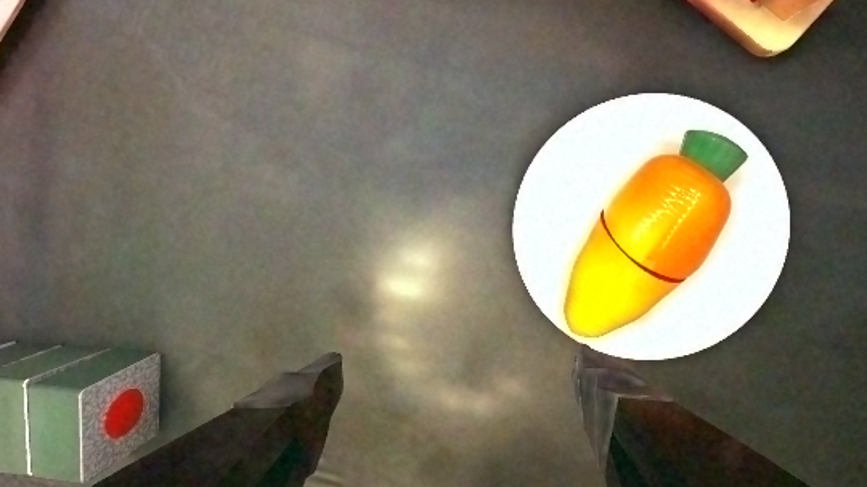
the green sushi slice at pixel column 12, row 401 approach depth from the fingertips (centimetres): 2.1
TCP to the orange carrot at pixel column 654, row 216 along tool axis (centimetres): 2.9
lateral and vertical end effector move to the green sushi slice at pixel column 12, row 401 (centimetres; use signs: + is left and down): (16.6, 4.1)
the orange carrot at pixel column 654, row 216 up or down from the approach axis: up
